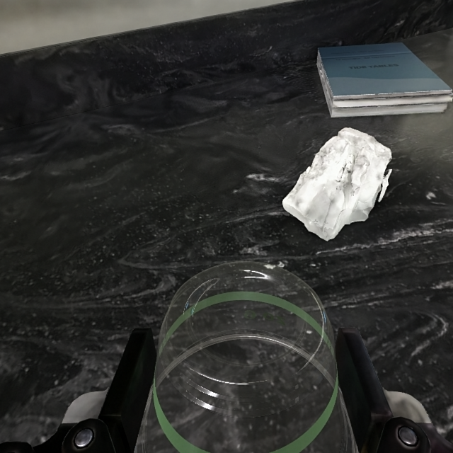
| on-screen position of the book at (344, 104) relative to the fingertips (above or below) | above |
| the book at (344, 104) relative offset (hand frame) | 5.4 inches to the right, 1.9 inches up, 13.9 inches forward |
